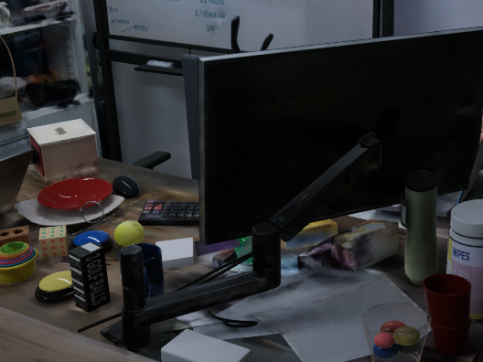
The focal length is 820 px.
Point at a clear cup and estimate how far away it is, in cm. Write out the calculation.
Position in the image: (388, 354)
Edges: (366, 338), (426, 338)
Size in the image = 426 - 366 = 60 px
Actual size: about 9.9 cm
Distance = focal length * actual size / size in the image = 820 * 9.9 / 60 = 135.3 cm
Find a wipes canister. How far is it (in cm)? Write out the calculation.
Position in the image: (477, 235)
Edges: (478, 323), (482, 199)
Size in the image = sqrt((482 - 478)^2 + (323 - 199)^2) = 124 px
Actual size: about 22.7 cm
Distance = focal length * actual size / size in the image = 820 * 22.7 / 124 = 150.1 cm
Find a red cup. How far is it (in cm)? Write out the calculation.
Position in the image: (450, 340)
Edges: (446, 274), (446, 355)
Size in the image = 355 - 274 = 81 px
Actual size: about 13.7 cm
Distance = focal length * actual size / size in the image = 820 * 13.7 / 81 = 138.7 cm
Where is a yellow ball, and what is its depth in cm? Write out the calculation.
Position in the image: (131, 236)
Edges: (114, 237), (143, 229)
Size in the image = sqrt((143 - 114)^2 + (237 - 229)^2) = 30 px
Actual size: about 6.3 cm
Distance = focal length * actual size / size in the image = 820 * 6.3 / 30 = 172.2 cm
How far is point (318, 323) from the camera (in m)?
1.501
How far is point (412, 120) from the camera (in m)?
1.633
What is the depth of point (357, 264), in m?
1.685
